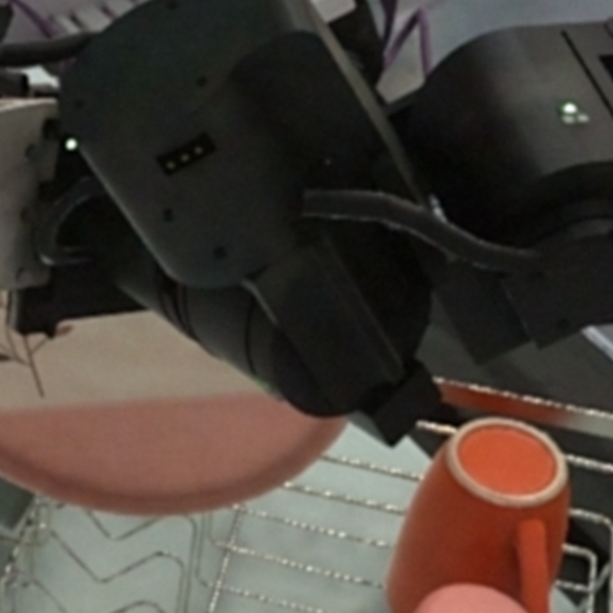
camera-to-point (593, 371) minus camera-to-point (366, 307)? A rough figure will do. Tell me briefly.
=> 25 inches more distance.
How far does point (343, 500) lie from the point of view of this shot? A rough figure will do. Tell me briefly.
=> 38 inches.
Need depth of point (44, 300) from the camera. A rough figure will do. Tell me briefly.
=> Close to 22 inches.
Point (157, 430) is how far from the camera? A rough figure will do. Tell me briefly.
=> Its depth is about 30 inches.
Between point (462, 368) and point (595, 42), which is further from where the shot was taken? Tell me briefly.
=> Probably point (462, 368).
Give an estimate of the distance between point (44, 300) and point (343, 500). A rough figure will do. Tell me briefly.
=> The distance is about 17 inches.
